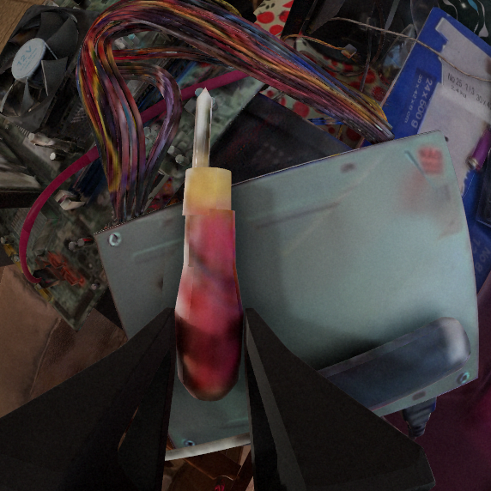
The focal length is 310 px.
Query: how far is point (203, 84) off the gripper line vertically in the hand cam
(in centimetres) Just the number. Use signs: + is up.
Result: +8.1
Query: Which way, up or down in the wrist camera picture, should the jaws move so they point straight at point (335, 172)?
Result: up
Query: gripper pushed 4 cm where it points... still short of point (335, 172)? Write 1 for yes and 0 for no.
Result: 0
Query: How far to the left or right of where the gripper is pointing is point (335, 172)? (in centimetres) Just the number. Use signs: + is right.
Result: +4.4
Query: would 6.3 cm of forward travel leave the gripper short of point (203, 84)
Write 1 for yes and 0 for no.
Result: 1
